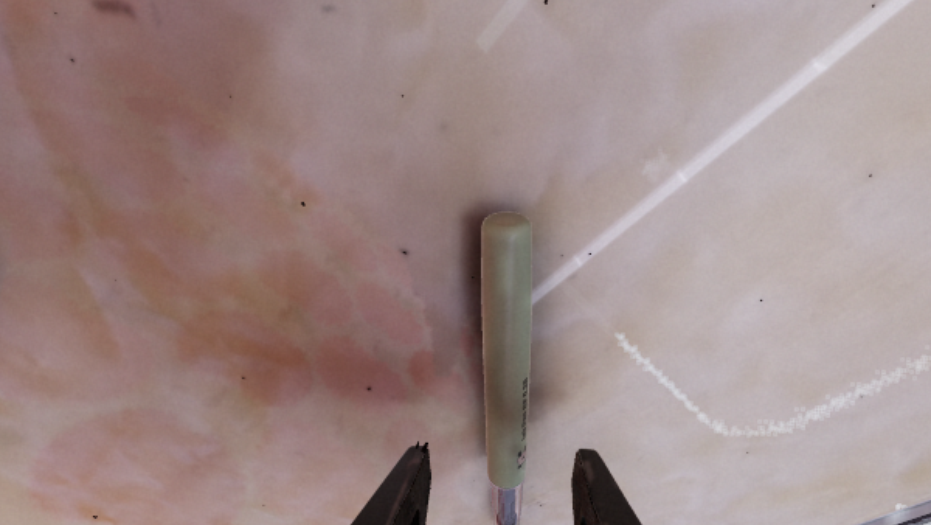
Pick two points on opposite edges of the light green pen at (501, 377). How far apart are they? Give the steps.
True span ≈ 1.1 cm
Endpoints: (484, 377), (529, 377)
Apparent span = 529 - 484 = 45 px
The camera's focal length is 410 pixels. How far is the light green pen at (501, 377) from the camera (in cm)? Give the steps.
Distance = focal length · true span / apparent span = 410 · 1.1 / 45 = 10.0 cm
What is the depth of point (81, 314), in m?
0.101
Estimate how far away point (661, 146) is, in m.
0.076
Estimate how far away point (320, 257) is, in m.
0.090
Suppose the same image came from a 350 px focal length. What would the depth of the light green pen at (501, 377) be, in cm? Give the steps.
Distance = focal length · true span / apparent span = 350 · 1.1 / 45 = 8.6 cm
